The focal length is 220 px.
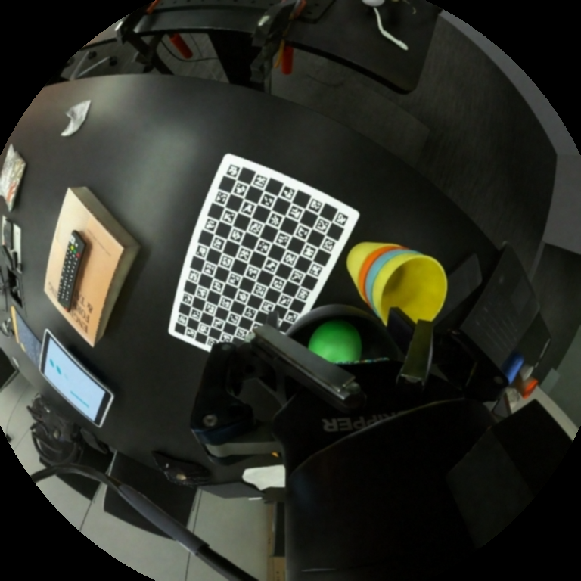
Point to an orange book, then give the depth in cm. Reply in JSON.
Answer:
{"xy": [105, 232], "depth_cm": 23.8}

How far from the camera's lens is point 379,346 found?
30.6 cm

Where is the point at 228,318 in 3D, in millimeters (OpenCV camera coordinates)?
(-95, 44, 330)

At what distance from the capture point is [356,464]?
0.111 feet

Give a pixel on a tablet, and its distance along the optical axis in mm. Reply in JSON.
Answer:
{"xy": [72, 386], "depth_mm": 342}

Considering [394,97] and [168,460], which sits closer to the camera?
[168,460]

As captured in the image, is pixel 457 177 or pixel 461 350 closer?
pixel 461 350

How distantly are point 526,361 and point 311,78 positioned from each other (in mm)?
1544

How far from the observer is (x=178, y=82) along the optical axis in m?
0.198

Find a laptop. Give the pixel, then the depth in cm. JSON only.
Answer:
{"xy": [511, 304], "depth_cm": 33.4}

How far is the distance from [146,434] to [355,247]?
0.758m

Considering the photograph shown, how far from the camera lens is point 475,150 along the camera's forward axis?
82.5cm

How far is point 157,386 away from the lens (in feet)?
1.293

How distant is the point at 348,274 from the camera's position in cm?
31.8

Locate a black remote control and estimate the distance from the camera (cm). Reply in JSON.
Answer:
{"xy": [76, 256], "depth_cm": 23.3}

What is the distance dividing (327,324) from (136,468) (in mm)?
1209

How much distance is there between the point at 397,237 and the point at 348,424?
30.4 cm

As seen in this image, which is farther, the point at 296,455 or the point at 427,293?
the point at 427,293

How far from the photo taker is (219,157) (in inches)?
9.95

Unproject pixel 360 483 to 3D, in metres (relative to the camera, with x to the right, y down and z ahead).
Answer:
(0.013, 0.037, 0.029)

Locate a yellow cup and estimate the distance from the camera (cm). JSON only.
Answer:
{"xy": [361, 256], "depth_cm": 24.2}

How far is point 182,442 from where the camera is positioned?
1.565 feet
